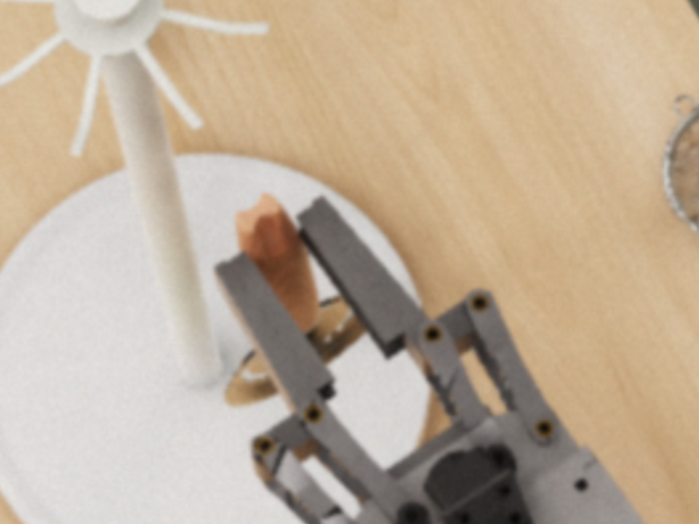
**Question:** Compute the depth of pixel (107, 482) in camera coordinates. (in meters)
**Answer:** 1.7 metres

**Question:** Measure pixel (107, 482) to pixel (300, 382), straight line. (in meters)
**Answer:** 0.4 metres

**Question:** Order pixel (300, 382) and pixel (697, 289) by distance to the camera: which is closest?
**Answer:** pixel (300, 382)

**Question:** Tell me the distance from the viewpoint to pixel (390, 239). (in meters)
**Answer:** 1.7 metres

**Question:** What's the distance from my viewpoint to pixel (3, 191) (meters)?
**Answer:** 1.7 metres

